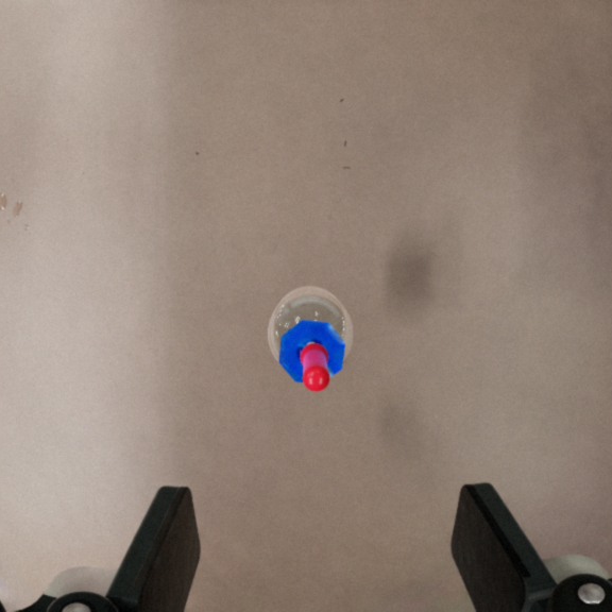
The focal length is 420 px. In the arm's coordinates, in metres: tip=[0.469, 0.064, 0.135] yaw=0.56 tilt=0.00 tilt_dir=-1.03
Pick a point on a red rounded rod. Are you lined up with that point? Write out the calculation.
Red rounded rod: pixel (309, 355)
Spot straight below the gripper: (316, 383)
Gap right in the picture ≈ -0.003 m
Gap up in the picture ≈ 0.007 m
Picture right, in the arm's axes = (cos(yaw), sin(yaw)) = (cos(0.56), sin(0.56)) = (0.847, 0.531)
Picture up, in the arm's axes = (-sin(yaw), cos(yaw)) = (-0.531, 0.847)
Move = gap right × picture right + gap up × picture up = -0.003 × (0.847, 0.531) + 0.007 × (-0.531, 0.847) = (-0.006, 0.004) m
New position = tip + move = (0.469, 0.064) + (-0.006, 0.004) = (0.463, 0.068) m
Distance to move = √((-0.006)² + 0.004²) = 0.007 m
Lined up (within 0.02 m)? 0.007 < 0.02, so yes
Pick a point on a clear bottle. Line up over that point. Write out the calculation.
Clear bottle: pixel (286, 336)
Spot straight below the gripper: (316, 383)
Gap right in the picture ≈ -0.016 m
Gap up in the picture ≈ 0.012 m
Picture right, in the arm's axes = (cos(yaw), sin(yaw)) = (cos(0.56), sin(0.56)) = (0.847, 0.531)
Picture up, in the arm's axes = (-sin(yaw), cos(yaw)) = (-0.531, 0.847)
Move = gap right × picture right + gap up × picture up = -0.016 × (0.847, 0.531) + 0.012 × (-0.531, 0.847) = (-0.020, 0.002) m
New position = tip + move = (0.469, 0.064) + (-0.020, 0.002) = (0.449, 0.066) m
Distance to move = √((-0.020)² + 0.002²) = 0.02010 m
Already lined up (within 0.02 m)? 0.02010 ≥ 0.02, so no
